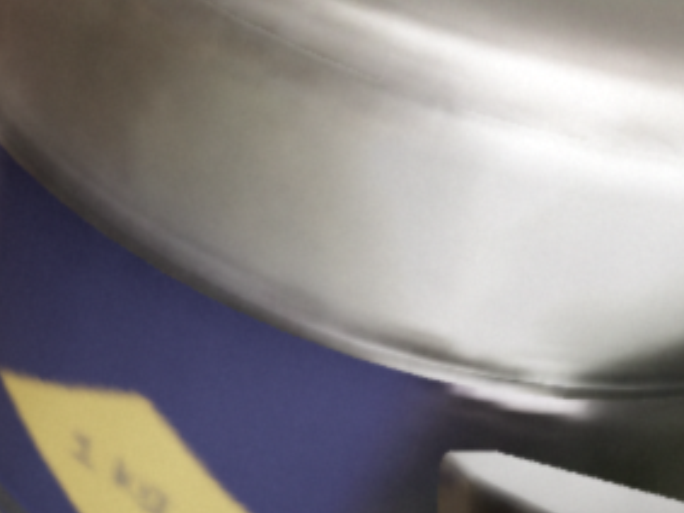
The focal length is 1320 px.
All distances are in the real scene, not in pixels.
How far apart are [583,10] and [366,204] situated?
0.04 metres

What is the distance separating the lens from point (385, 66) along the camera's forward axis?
0.16 metres

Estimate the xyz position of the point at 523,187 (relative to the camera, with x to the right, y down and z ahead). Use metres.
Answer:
(0.022, -0.008, 0.162)

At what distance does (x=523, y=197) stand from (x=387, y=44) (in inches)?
0.99

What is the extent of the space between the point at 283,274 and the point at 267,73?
0.103 feet

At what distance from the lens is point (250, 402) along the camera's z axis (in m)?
0.20

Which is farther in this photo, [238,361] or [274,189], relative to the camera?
[238,361]

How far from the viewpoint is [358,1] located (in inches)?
6.32

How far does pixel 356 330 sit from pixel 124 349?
0.04m

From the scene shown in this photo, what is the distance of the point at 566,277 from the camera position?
6.82 inches

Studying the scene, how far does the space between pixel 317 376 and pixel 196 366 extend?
20 mm

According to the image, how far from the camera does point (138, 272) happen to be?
0.20 m

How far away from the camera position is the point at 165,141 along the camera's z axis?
174 millimetres

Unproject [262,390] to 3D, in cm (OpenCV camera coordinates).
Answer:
(-1.2, 2.0, 20.0)

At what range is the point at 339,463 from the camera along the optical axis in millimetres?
207

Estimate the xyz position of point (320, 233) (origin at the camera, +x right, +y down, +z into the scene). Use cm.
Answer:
(-0.3, -0.3, 17.3)

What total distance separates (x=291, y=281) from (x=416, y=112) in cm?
3.4

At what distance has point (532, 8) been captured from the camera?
16.9 centimetres

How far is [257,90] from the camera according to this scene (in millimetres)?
162
